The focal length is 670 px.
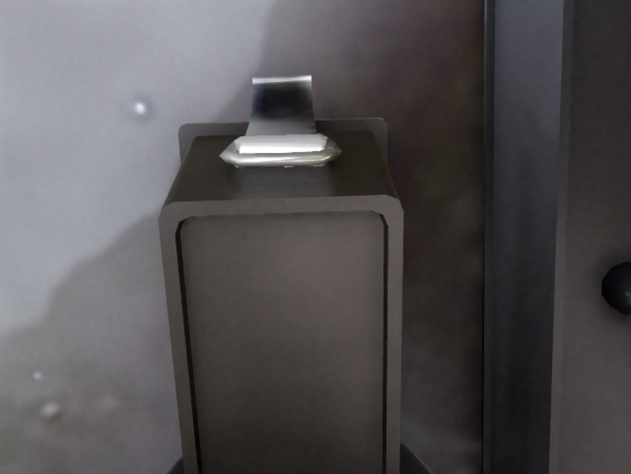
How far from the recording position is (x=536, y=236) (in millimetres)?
125

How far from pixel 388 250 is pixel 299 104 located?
0.036 metres

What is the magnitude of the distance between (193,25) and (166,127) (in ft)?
0.072

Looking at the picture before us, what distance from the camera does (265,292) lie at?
79mm

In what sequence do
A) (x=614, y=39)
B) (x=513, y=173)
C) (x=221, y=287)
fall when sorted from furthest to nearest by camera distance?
(x=513, y=173)
(x=614, y=39)
(x=221, y=287)

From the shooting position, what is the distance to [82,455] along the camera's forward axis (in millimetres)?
157

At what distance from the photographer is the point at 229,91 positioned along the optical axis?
142mm

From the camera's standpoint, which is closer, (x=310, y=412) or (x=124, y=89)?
(x=310, y=412)

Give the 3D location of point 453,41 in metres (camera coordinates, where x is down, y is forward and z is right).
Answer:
(-0.041, 0.142, 0.029)

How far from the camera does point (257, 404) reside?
83 millimetres

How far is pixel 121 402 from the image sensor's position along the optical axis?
6.10 inches

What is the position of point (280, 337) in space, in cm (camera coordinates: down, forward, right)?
(1.2, 8.0, -0.4)

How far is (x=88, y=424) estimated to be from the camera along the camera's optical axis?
156mm

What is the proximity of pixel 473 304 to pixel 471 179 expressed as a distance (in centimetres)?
2.9

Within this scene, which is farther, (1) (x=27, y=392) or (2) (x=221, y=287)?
(1) (x=27, y=392)

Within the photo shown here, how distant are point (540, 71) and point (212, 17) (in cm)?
6.6

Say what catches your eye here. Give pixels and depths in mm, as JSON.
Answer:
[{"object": "dark rectangular metal tray", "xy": [323, 278], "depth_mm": 78}]

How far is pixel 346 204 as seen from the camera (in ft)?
0.243
